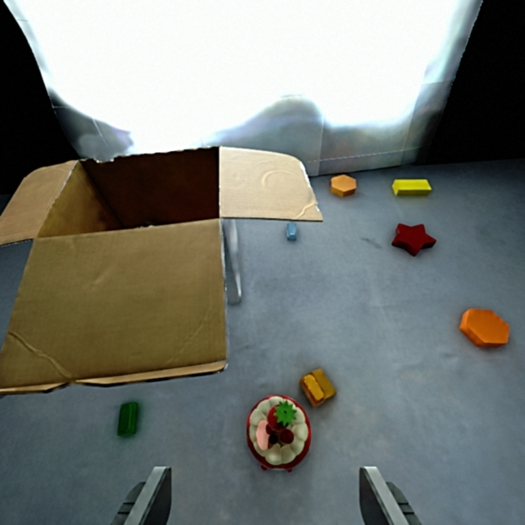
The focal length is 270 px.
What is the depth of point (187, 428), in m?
0.307
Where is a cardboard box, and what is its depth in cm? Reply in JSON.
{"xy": [111, 326], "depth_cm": 22.2}
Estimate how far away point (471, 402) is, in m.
0.309
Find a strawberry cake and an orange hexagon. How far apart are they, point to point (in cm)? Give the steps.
Strawberry cake: at (282, 435), depth ≈ 25.6 cm
Orange hexagon: at (480, 329), depth ≈ 34.3 cm
Gap across the image ≈ 26.7 cm
Depth gap = 34.3 - 25.6 = 8.7 cm
Straight-line distance = sqrt(gap across the image^2 + depth gap^2) = sqrt(26.7^2 + 8.7^2) = 28.1 cm
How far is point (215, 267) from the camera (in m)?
0.243
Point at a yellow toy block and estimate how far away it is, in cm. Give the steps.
Pixel: (316, 391)
Opposite edges: (306, 394), (328, 380)
Size in pixels = sqrt((328 - 306)^2 + (394 - 380)^2) = 26 px
Real size ≈ 3.2 cm
Distance from the camera = focal length * real size / size in pixels = 270 * 3.2 / 26 = 33.2 cm
